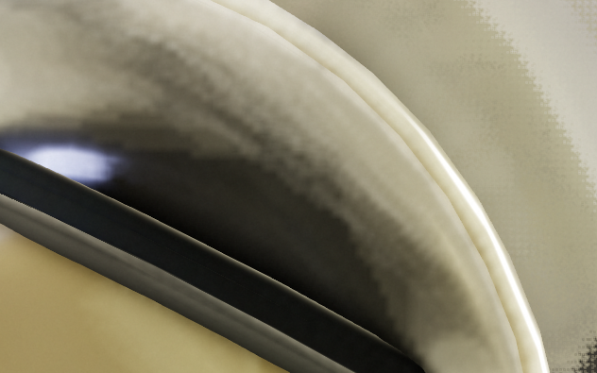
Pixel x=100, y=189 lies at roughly 625 mm from the camera.
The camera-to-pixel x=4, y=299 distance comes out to 630 mm.
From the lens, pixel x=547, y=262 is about 602 mm away.
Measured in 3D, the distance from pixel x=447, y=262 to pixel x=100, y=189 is 82 mm.
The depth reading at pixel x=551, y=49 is 578 mm.
